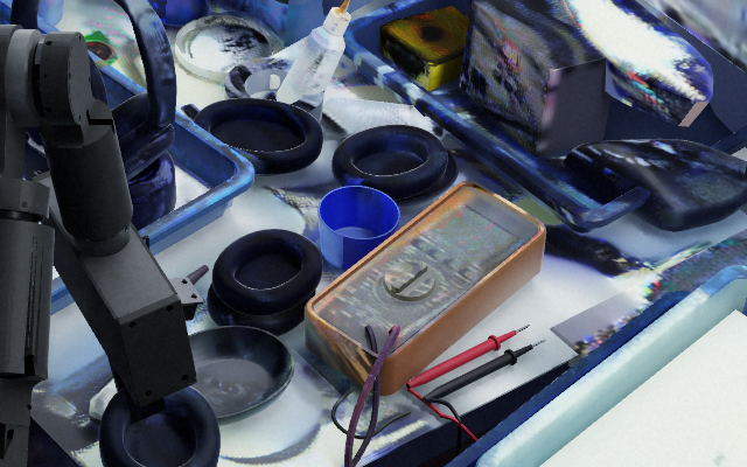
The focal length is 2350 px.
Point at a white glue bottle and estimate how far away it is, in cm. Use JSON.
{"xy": [323, 61], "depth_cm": 199.1}
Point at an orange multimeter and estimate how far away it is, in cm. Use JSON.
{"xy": [416, 265], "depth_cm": 180.3}
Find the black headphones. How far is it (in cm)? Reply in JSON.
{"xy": [151, 136], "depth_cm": 179.8}
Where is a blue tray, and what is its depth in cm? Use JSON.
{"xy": [559, 194], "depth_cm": 192.0}
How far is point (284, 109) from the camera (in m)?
1.97
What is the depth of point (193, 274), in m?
1.83
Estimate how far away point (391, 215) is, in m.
1.89
